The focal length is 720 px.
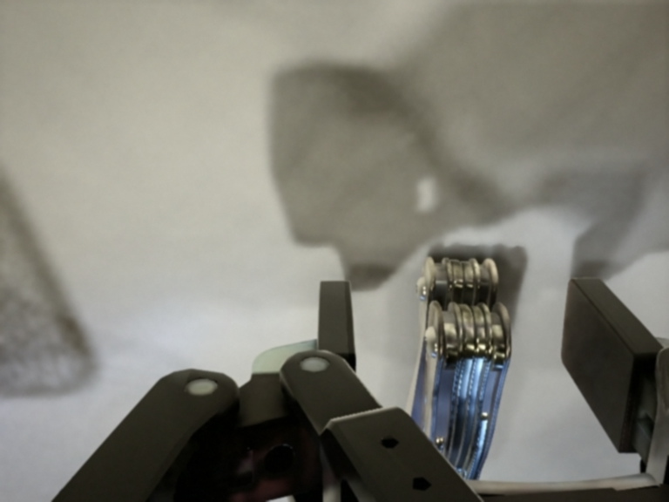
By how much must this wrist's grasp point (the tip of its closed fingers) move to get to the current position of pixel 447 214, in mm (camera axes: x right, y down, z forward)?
(-3, -24, -5)

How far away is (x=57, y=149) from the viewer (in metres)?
0.150

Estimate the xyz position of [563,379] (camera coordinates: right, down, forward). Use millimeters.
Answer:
(69, 39, 219)

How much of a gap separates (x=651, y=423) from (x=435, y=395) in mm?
51

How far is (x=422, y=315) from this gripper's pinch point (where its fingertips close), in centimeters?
1.0

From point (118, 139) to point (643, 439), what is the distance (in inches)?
4.57

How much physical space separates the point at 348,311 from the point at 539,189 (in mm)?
52

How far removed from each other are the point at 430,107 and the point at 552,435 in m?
0.146

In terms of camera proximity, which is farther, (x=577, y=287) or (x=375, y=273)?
(x=375, y=273)

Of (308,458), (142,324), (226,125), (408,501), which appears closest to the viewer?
(408,501)

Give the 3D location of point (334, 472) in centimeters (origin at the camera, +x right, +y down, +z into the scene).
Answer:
(0.0, 3.1, 10.0)

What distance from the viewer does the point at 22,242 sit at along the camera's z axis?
171mm

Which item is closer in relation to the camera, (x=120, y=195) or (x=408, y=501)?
(x=408, y=501)

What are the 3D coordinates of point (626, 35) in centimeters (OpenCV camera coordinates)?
(5.4, -4.0, 13.3)

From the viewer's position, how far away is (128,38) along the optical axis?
13.2cm

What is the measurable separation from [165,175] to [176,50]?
0.103 ft

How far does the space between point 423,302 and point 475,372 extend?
0.071 feet

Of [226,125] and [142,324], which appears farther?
[142,324]

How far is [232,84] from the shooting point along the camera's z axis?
0.457 feet

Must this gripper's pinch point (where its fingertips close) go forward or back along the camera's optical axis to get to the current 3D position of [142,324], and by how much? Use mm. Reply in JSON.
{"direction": "forward", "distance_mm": 24}

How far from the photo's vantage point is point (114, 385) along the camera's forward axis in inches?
8.55

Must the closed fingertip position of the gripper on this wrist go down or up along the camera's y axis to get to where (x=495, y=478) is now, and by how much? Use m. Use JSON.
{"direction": "down", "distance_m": 0.069}

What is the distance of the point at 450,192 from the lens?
0.161m

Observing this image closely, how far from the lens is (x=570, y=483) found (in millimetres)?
99

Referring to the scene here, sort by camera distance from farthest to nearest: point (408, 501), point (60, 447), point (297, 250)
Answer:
point (60, 447) → point (297, 250) → point (408, 501)

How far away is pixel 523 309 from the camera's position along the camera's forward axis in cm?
19.3

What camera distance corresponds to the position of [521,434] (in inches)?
9.61
